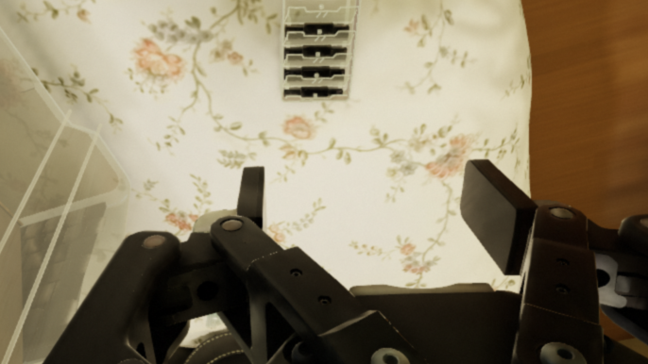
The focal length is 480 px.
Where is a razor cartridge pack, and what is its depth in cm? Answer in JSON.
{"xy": [322, 54], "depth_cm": 29.8}
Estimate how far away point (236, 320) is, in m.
0.119
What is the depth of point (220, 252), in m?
0.113
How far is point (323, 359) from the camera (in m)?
0.079
